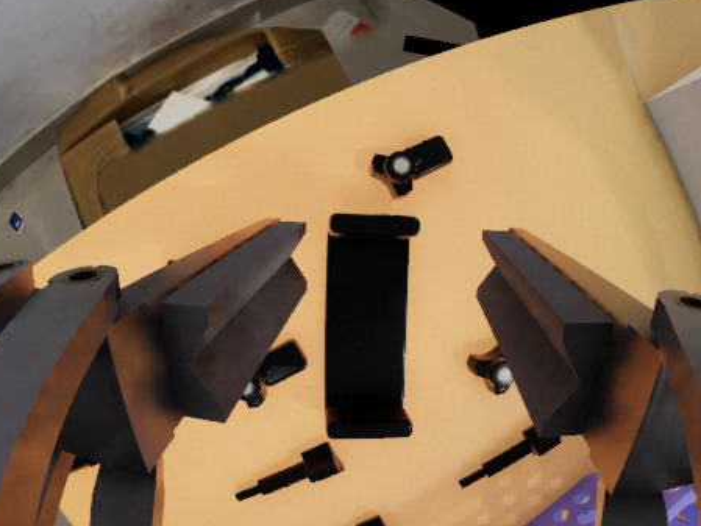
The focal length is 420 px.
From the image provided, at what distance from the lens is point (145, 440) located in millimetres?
49

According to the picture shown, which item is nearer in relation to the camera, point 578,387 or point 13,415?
point 13,415

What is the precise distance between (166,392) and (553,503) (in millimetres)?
187

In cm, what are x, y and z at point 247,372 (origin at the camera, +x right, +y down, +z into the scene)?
(-1.8, 1.9, 7.0)

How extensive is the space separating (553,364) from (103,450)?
6.8 cm

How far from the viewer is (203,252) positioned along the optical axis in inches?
3.05

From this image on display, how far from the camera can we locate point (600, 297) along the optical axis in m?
0.055

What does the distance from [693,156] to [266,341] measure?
0.203 meters

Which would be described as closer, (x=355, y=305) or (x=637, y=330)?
(x=637, y=330)

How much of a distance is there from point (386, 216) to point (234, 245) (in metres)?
0.062

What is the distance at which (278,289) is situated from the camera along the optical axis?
97mm

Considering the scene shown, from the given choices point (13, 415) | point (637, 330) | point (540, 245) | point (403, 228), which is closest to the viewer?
point (13, 415)

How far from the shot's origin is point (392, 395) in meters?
0.150

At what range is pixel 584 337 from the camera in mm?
49

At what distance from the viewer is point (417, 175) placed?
5.75 inches

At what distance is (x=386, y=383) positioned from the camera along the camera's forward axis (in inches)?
5.90

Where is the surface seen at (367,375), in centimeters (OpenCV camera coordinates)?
(0.6, 4.1, 14.9)
